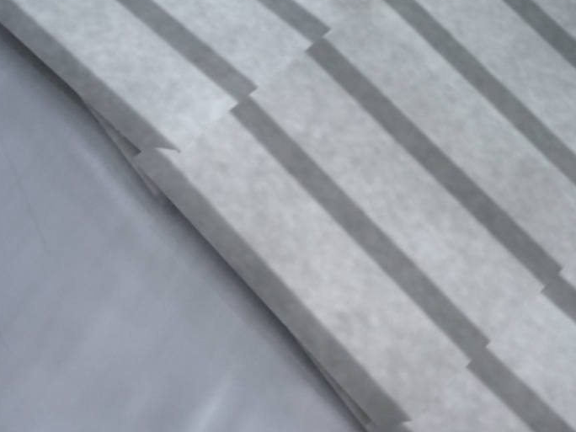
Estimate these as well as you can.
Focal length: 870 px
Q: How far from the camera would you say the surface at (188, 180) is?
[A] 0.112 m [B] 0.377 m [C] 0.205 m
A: C
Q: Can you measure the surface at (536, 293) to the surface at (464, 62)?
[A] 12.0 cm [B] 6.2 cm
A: B
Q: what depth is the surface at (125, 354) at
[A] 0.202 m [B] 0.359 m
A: A
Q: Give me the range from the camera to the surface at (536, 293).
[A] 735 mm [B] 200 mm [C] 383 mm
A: B
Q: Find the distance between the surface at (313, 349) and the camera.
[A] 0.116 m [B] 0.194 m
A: B
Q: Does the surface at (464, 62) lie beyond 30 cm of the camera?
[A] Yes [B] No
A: B
